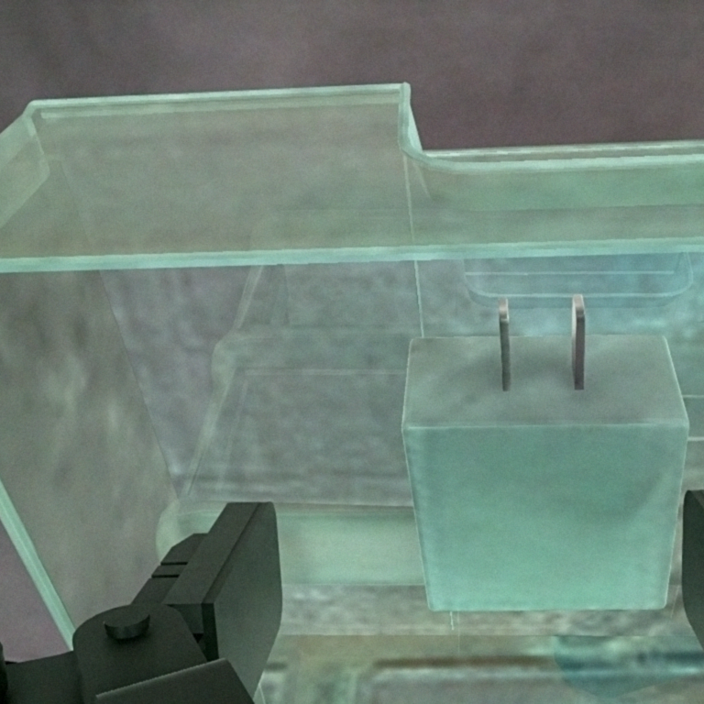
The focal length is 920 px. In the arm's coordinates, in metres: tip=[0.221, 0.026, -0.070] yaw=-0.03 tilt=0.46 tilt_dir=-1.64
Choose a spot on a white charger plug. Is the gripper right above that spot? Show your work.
White charger plug: pixel (592, 433)
Spot straight below the gripper: (478, 489)
Offset right in the image ≈ 0.020 m
Offset up in the image ≈ 0.014 m
Image right, in the arm's axes = (cos(yaw), sin(yaw)) = (cos(-0.03), sin(-0.03)) = (1.000, -0.030)
Image up, in the arm's axes = (-sin(yaw), cos(yaw)) = (0.030, 1.000)
Move = offset right · image right + offset up · image up = 0.020 · (1.000, -0.030) + 0.014 · (0.030, 1.000) = (0.020, 0.013) m
Goal = tip + move = (0.221, 0.026) + (0.020, 0.013) = (0.241, 0.039) m
Distance to move = √(0.020² + 0.013²) = 0.024 m
Lined up (within 0.02 m)? 0.024 ≥ 0.02, so no
